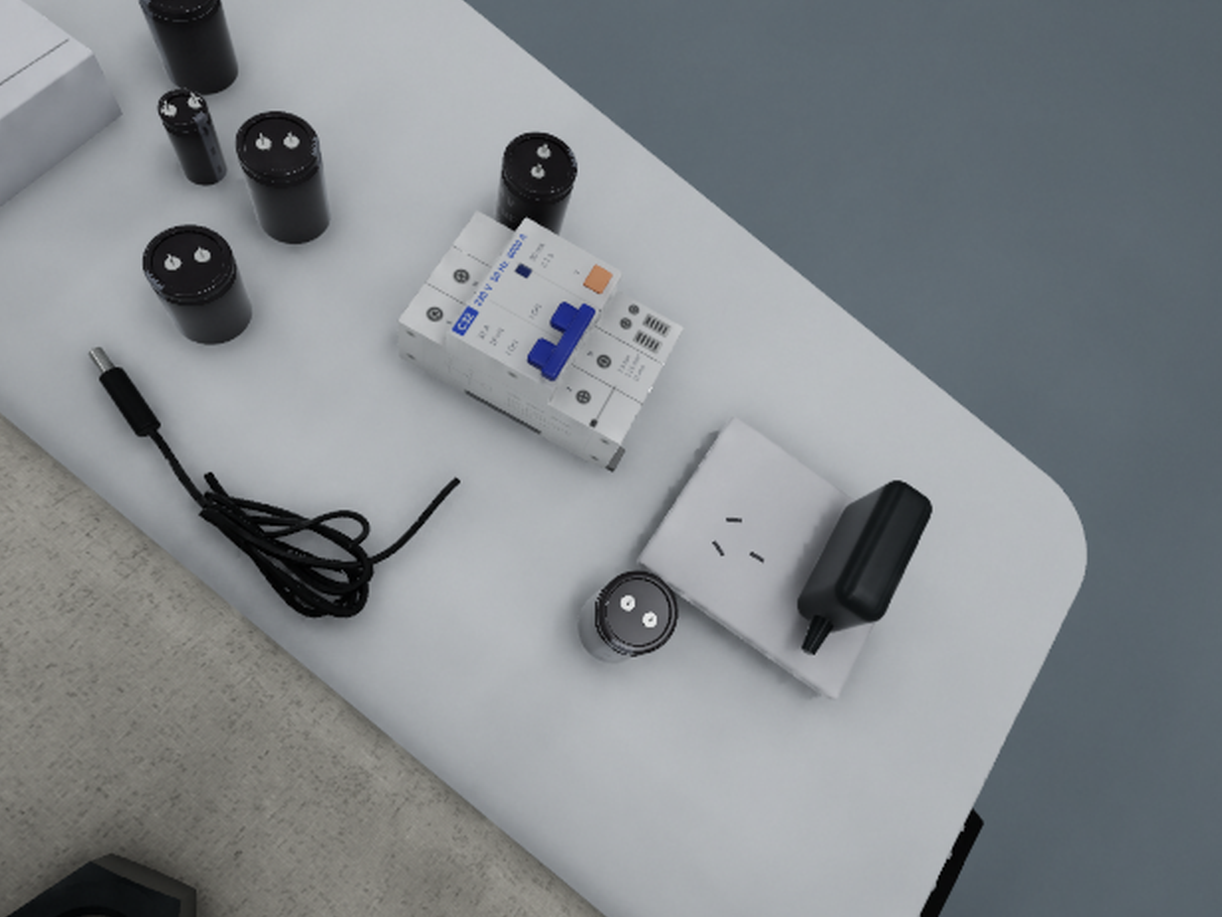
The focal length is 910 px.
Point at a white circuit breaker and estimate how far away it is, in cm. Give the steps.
Pixel: (566, 376)
Edges: (432, 270), (650, 390)
Size in pixels = sqrt((650 - 432)**2 + (390 - 270)**2) = 249 px
True size ~ 10.0 cm
Distance = focal length * true size / size in pixels = 910 * 10.0 / 249 = 36.5 cm
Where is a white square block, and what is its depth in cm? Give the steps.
Pixel: (725, 538)
Edges: (692, 476), (888, 605)
Size in pixels = sqrt((888 - 692)**2 + (605 - 476)**2) = 235 px
True size ~ 9.7 cm
Distance = focal length * true size / size in pixels = 910 * 9.7 / 235 = 37.6 cm
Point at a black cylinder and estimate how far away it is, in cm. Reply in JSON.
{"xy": [175, 255], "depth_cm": 33.4}
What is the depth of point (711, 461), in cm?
38.7
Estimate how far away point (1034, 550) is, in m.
0.440
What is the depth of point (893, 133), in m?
1.476
